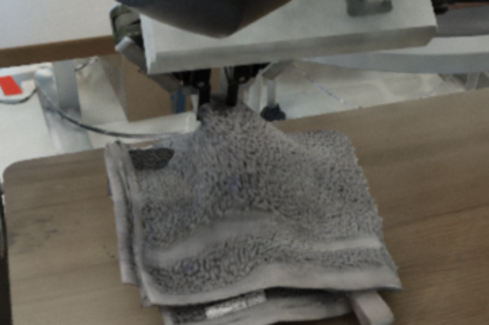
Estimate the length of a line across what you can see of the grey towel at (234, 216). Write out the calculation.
True size ≈ 17.6 cm
Edge pixels: (116, 227), (376, 205)
Size in the image = √((376 - 116)² + (227 - 205)²) = 261 px
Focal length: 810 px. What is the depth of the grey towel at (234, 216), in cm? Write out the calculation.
Depth = focal length × true size / size in the image = 810 × 17.6 / 261 = 54.6 cm
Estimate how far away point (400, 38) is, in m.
0.367
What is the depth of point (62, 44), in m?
0.570
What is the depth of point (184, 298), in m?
0.483
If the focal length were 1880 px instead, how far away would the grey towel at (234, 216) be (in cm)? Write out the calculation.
Depth = focal length × true size / size in the image = 1880 × 17.6 / 261 = 126.8 cm
